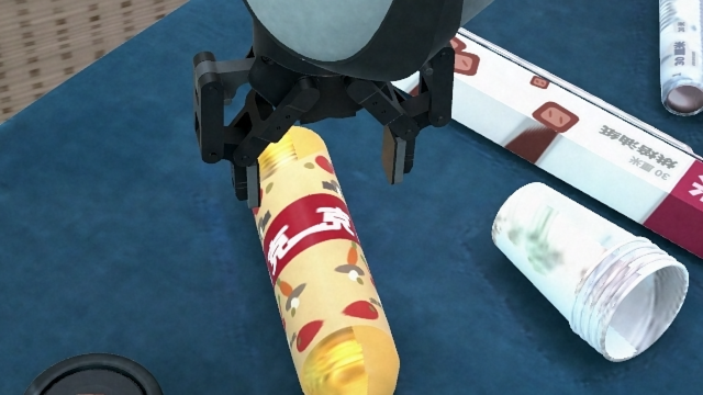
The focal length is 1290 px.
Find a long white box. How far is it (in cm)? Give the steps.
Pixel: (533, 119)
Endpoints: (560, 178), (599, 108)
Apparent size = √((599 - 560)² + (178 - 108)²) = 80 px
Real size ≈ 5.6 cm
Depth = focal length × real size / apparent size = 1290 × 5.6 / 80 = 90.3 cm
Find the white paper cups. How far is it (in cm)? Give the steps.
Pixel: (601, 284)
Endpoints: (502, 205), (666, 328)
Apparent size = √((666 - 502)² + (328 - 205)²) = 205 px
Real size ≈ 12.8 cm
Depth = focal length × real size / apparent size = 1290 × 12.8 / 205 = 80.5 cm
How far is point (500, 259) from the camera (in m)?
0.853
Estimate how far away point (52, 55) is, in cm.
176.3
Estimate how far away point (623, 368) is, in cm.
79.6
